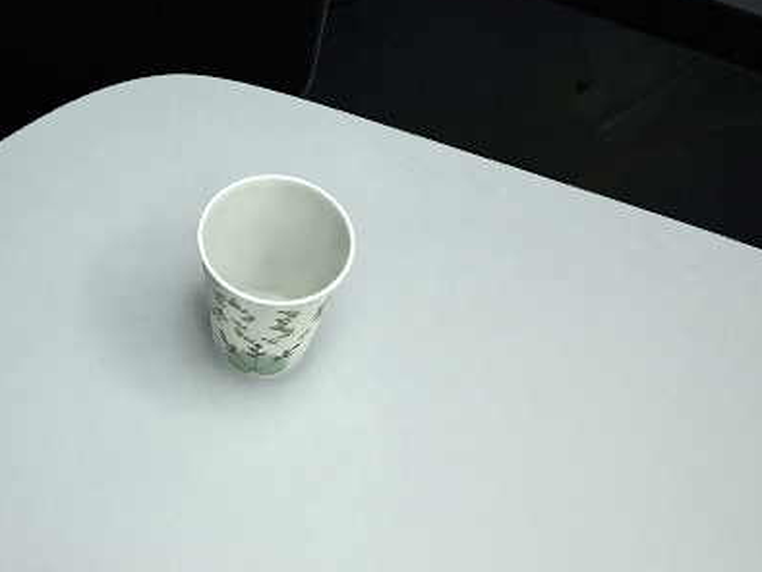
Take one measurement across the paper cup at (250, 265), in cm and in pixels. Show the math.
Physical size ~ 8.1 cm
Edges: (197, 236), (326, 306)
Size in the image = sqrt((326 - 197)**2 + (306 - 236)**2) = 147 px
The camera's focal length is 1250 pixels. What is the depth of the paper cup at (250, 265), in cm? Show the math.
Distance = focal length * physical size / size in the image = 1250 * 8.1 / 147 = 68.9 cm
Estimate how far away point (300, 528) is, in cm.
70.3
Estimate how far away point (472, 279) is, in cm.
81.9
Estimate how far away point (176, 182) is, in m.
0.840
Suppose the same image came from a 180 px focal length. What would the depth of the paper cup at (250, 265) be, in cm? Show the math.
Distance = focal length * physical size / size in the image = 180 * 8.1 / 147 = 9.9 cm
